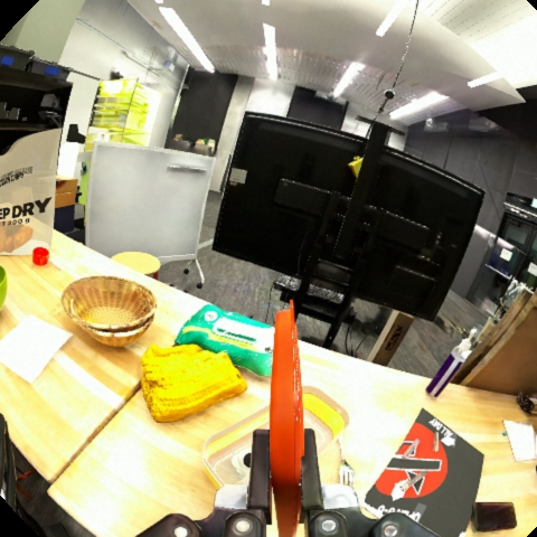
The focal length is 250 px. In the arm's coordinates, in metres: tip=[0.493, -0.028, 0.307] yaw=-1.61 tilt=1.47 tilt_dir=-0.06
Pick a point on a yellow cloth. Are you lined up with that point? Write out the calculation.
Yellow cloth: at (191, 380)
Where the gripper would land, going straight down: (225, 527)
Gap right in the image ≈ -0.094 m
Gap up in the image ≈ 0.217 m
Image right, in the arm's axes = (cos(yaw), sin(yaw)) = (cos(-1.61), sin(-1.61)) = (-0.039, -0.999)
Image up, in the arm's axes = (-sin(yaw), cos(yaw)) = (0.999, -0.039)
Move = gap right × image right + gap up × image up = -0.094 × (-0.039, -0.999) + 0.217 × (0.999, -0.039) = (0.220, 0.085) m
New position = tip + move = (0.493, -0.028) + (0.220, 0.085) = (0.713, 0.057) m
Length of the move = √(0.220² + 0.085²) = 0.236 m
Lined up (within 0.02 m)? 0.236 ≥ 0.02, so no
